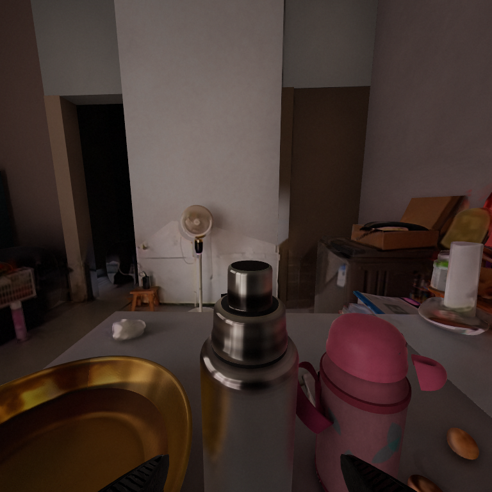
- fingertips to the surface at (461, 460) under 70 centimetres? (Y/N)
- Y
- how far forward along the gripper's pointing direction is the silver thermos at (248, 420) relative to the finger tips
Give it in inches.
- Looks like 0.9 inches.
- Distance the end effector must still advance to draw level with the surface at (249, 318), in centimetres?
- 2.2 centimetres.
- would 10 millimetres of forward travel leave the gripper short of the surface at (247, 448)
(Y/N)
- Y
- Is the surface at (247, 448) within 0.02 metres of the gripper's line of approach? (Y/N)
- N
